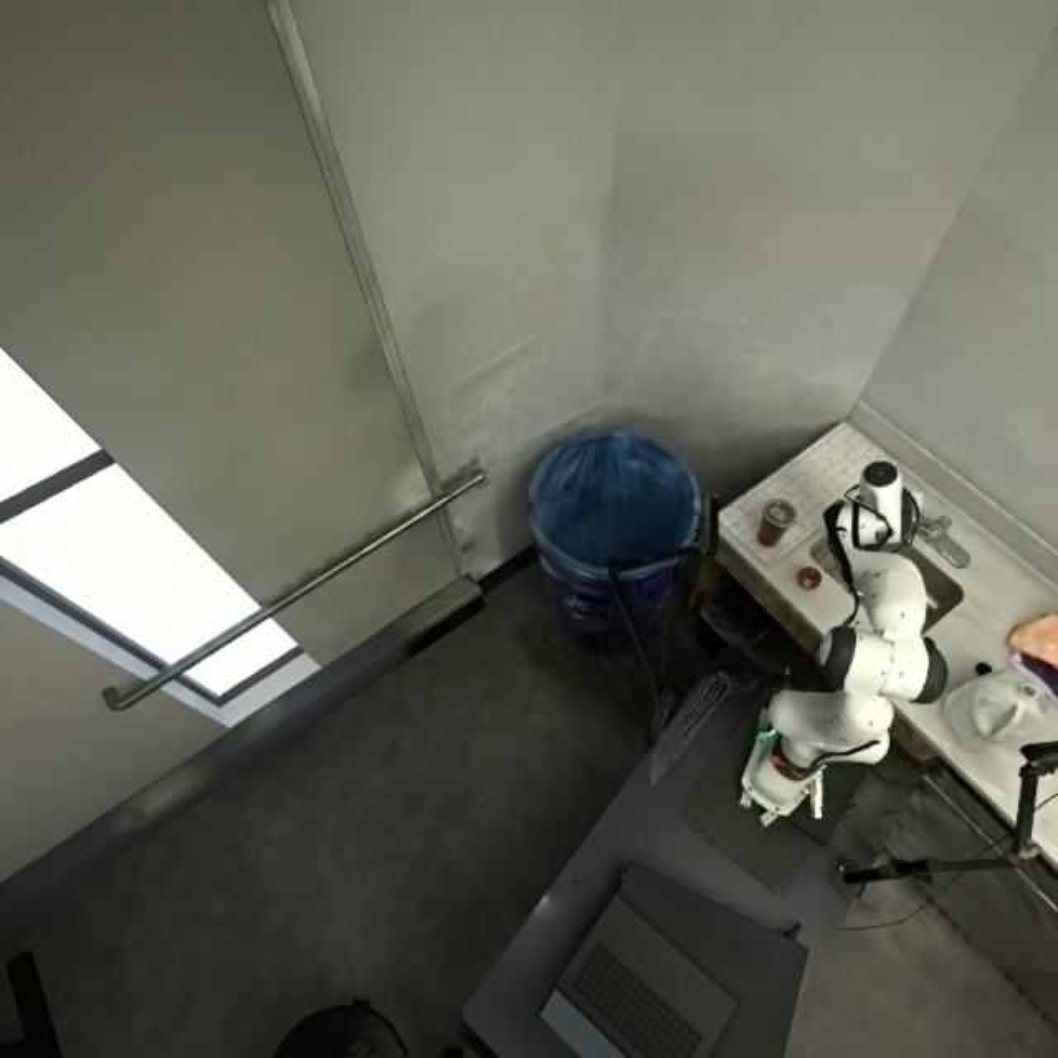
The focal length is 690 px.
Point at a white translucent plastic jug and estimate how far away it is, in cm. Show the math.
Position in the image: (1024, 706)
Edges: (954, 730), (1039, 687)
Apparent size = sqrt((1039 - 954)^2 + (730 - 687)^2) = 95 px
Physical size ≈ 23.2 cm
Depth = focal length * physical size / apparent size = 690 * 23.2 / 95 = 168.5 cm
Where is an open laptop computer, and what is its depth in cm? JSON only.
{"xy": [607, 1007], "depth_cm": 154.7}
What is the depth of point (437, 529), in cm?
239.9
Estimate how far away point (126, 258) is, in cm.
117.6
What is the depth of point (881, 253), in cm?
176.4
